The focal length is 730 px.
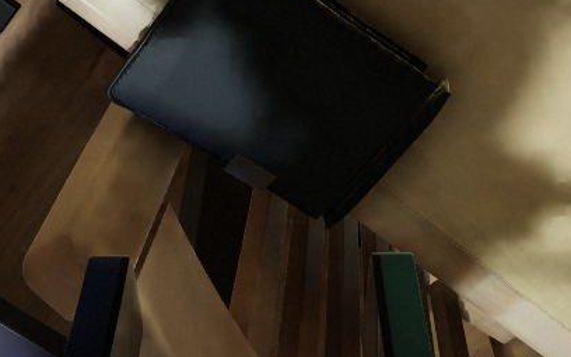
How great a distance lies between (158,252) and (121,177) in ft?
0.103

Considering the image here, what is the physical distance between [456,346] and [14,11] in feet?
2.642

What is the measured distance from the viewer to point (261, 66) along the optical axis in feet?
0.927

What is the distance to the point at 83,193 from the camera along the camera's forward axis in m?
0.259

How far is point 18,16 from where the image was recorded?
1083 millimetres

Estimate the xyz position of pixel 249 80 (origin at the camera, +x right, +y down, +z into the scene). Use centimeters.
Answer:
(-1.4, -3.8, 28.6)

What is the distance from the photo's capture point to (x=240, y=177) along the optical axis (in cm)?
31.3

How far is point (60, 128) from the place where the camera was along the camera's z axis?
1177 millimetres

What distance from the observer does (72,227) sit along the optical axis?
0.795 ft

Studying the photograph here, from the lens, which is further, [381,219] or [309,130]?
[381,219]

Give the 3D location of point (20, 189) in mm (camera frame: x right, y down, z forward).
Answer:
(-450, 19, 1232)

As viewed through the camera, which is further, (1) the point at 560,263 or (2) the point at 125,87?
(1) the point at 560,263

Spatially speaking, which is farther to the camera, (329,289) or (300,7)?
(329,289)

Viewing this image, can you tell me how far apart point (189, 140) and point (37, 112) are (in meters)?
0.935

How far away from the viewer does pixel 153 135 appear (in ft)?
0.984

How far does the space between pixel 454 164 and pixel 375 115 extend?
0.199 ft

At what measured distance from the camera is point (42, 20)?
3.566ft
